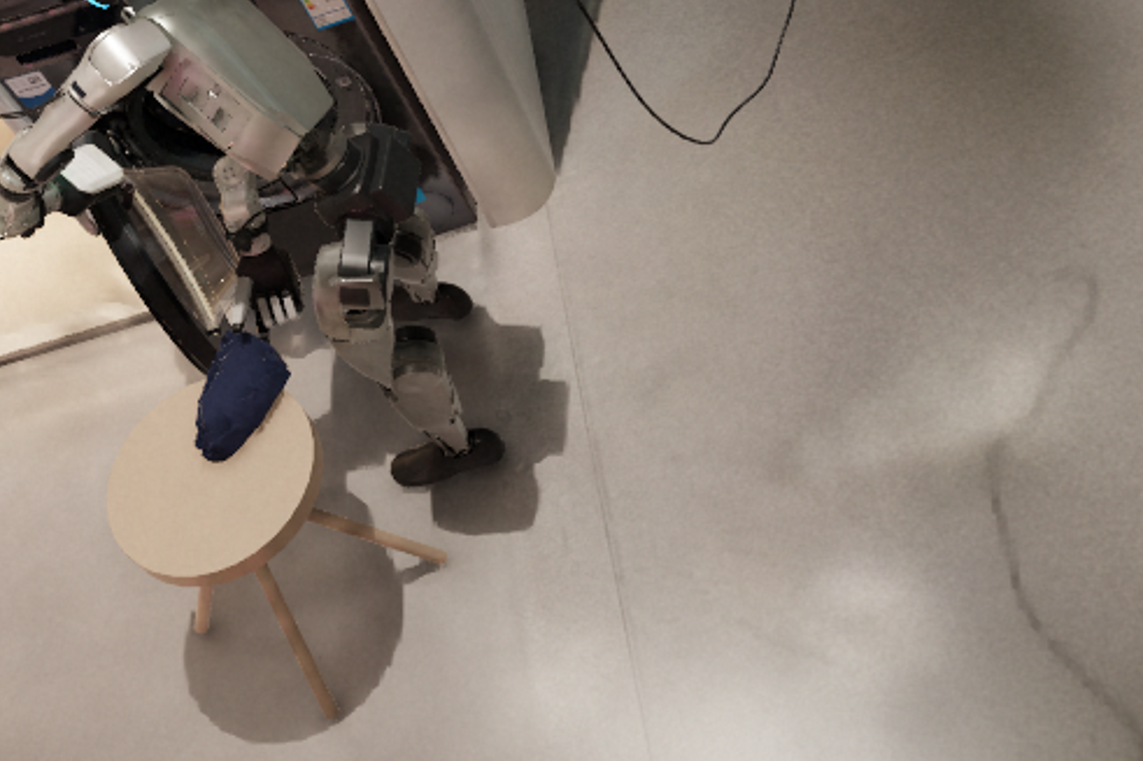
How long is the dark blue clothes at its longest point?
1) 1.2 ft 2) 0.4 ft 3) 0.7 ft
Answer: 3
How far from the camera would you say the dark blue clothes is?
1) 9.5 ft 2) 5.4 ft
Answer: 1
